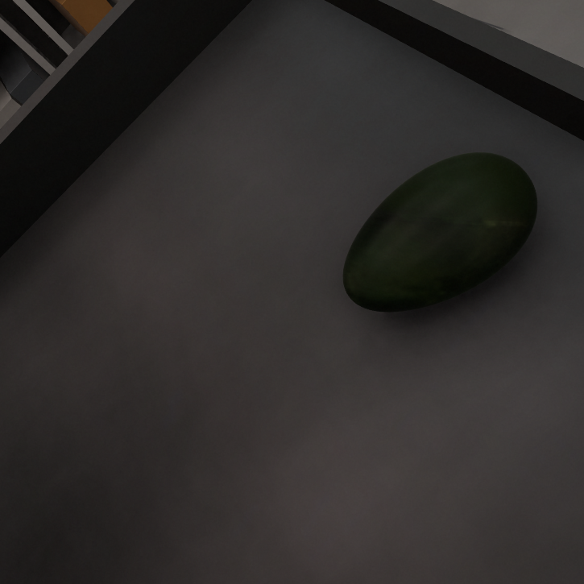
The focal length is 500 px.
the green mango @ 391,263 distance from viewpoint	9.5 inches
extra camera distance the point at 116,22 compared to the point at 338,147	2.3 inches
closer to viewer the point at 499,537 vs the point at 226,34	The point at 499,537
the point at 570,488 depth value	8.9 inches
